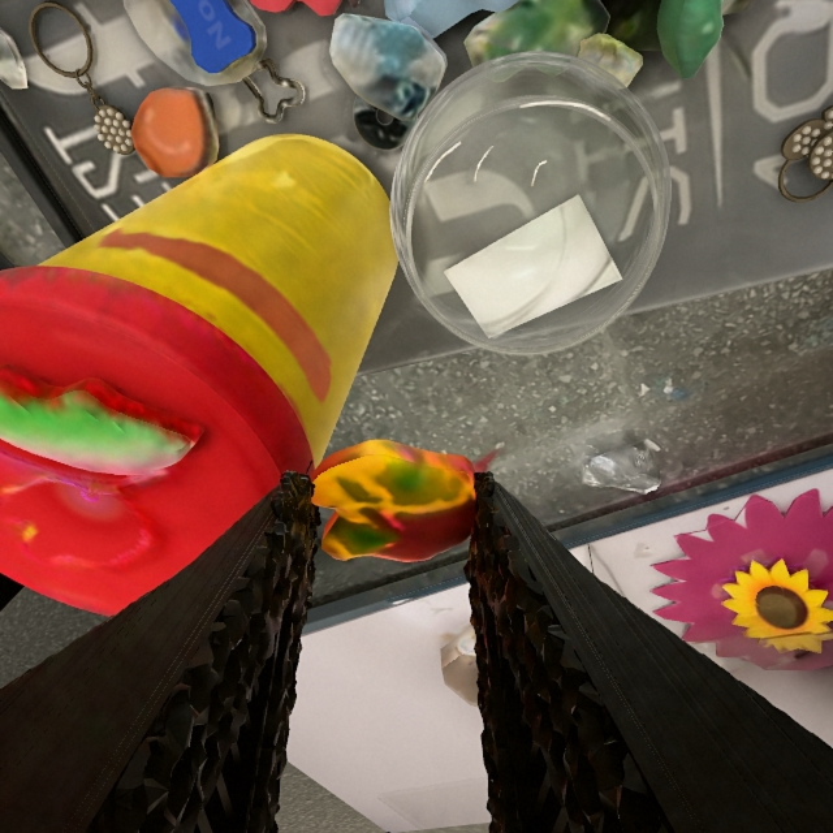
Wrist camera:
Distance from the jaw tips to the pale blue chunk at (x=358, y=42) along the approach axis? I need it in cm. 13.9 centimetres
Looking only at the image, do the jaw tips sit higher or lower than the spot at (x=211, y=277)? lower
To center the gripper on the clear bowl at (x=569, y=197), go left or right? right
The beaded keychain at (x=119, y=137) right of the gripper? no
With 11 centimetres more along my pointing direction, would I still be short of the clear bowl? yes
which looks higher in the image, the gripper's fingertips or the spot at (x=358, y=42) the spot at (x=358, y=42)
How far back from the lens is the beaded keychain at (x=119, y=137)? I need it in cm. 22.8 centimetres
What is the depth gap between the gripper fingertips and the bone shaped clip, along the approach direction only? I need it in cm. 16.9 centimetres
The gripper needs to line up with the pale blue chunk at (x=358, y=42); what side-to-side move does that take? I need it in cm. 1.1 centimetres to the left
